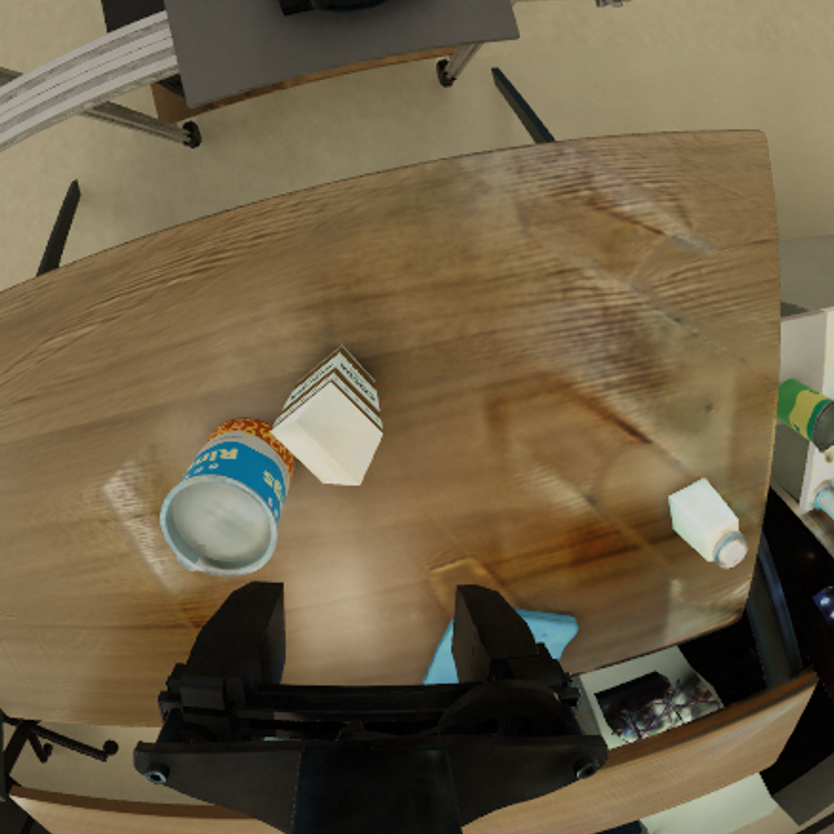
The three-part move needed to put the fingertips on pixel (x=164, y=336) is 13 cm to the left, 8 cm up and 19 cm forward.
Centering the tool tip on the blue cylindrical container at (x=223, y=507) calls for a sideways translation of 8 cm to the left.
Looking through the camera, the white salt shaker at (x=699, y=524) is about 33 cm away.
The straight-line distance between the gripper tips and pixel (x=655, y=595) is 37 cm.
Distance from the fingertips to pixel (x=320, y=587): 26 cm.
Moving straight along its axis, the tool tip reaches the level of the blue cylindrical container at (x=223, y=507) after 13 cm.
